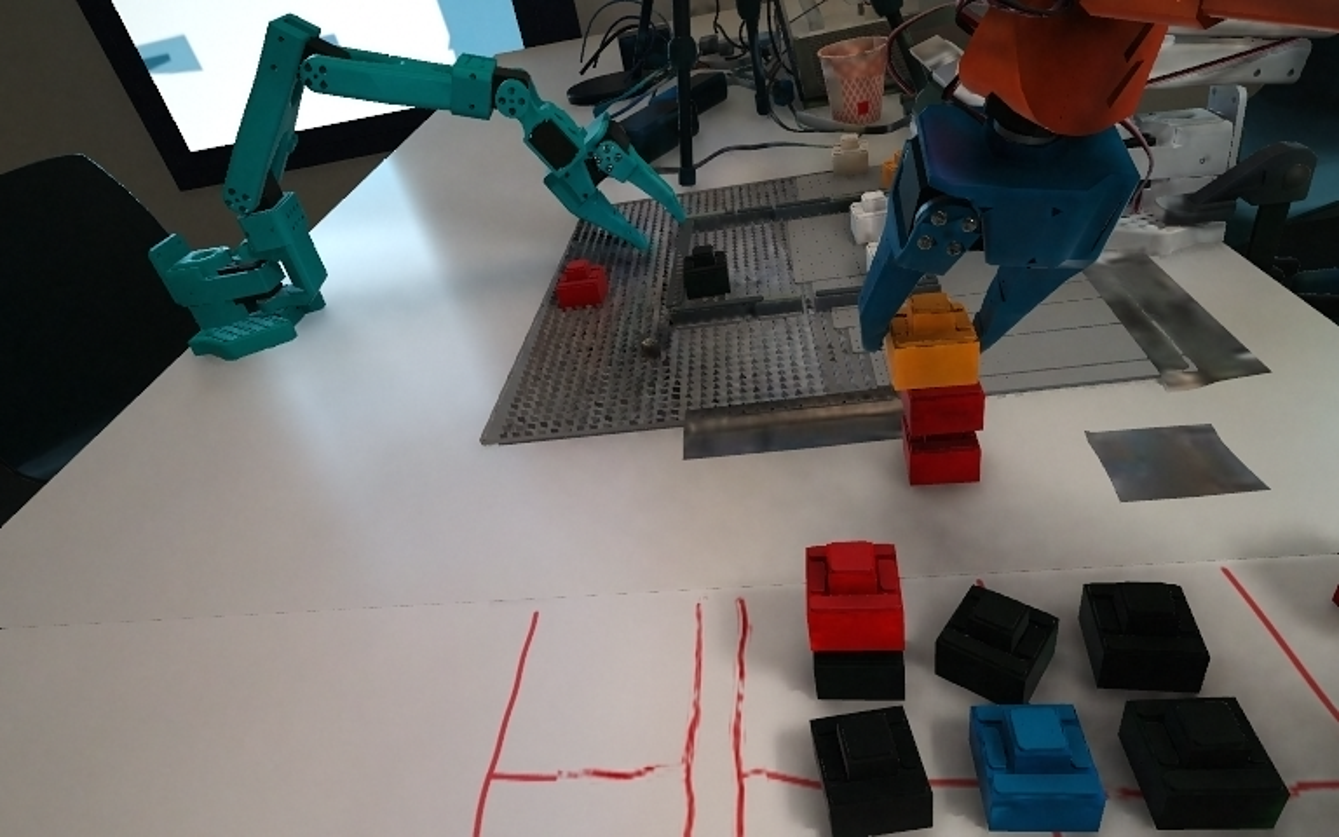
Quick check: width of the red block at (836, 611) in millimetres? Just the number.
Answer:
32
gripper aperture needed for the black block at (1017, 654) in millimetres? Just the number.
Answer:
38
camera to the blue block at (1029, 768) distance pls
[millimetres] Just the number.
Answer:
240
